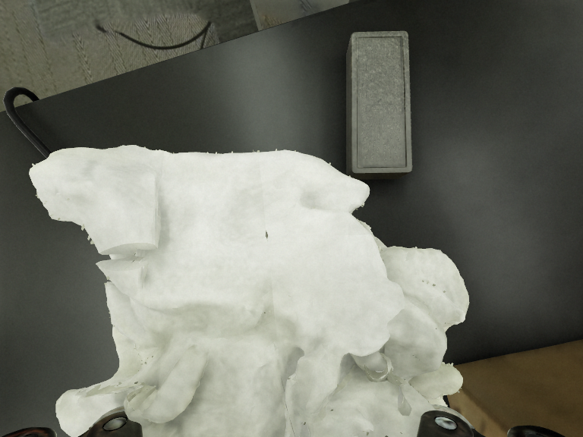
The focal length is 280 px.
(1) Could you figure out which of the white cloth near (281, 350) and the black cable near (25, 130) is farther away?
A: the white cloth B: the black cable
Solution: B
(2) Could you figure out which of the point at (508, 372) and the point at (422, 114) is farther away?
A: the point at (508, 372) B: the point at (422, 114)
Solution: B
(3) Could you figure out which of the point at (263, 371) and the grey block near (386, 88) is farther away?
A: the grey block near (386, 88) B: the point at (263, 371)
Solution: A
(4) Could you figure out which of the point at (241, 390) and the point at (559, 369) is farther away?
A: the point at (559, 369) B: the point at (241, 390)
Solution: A
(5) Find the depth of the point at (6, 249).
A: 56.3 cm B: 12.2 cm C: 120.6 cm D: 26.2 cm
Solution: D
